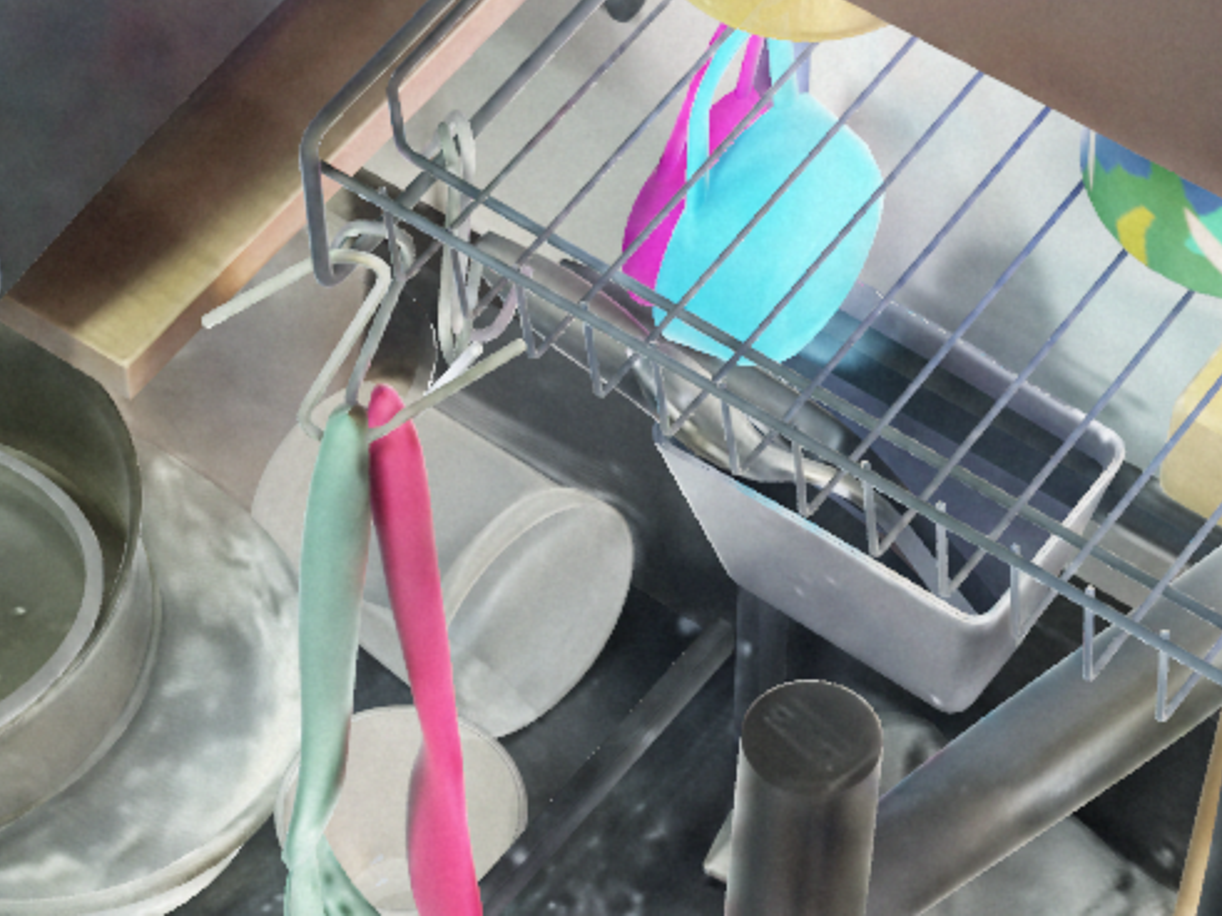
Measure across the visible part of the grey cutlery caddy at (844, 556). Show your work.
Physical size ~ 12.2 cm
Endpoints: (652, 436), (1007, 658)
Size in the image = sqrt((1007 - 652)**2 + (658 - 436)**2) = 419 px
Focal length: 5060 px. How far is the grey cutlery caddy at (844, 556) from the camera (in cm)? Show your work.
Distance from the camera = focal length * physical size / size in the image = 5060 * 12.2 / 419 = 147.3 cm
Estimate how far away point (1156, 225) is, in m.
1.181
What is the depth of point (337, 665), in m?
1.326
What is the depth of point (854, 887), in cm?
120.4
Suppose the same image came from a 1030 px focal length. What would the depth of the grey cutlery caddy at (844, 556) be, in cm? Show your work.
Distance from the camera = focal length * physical size / size in the image = 1030 * 12.2 / 419 = 30.0 cm
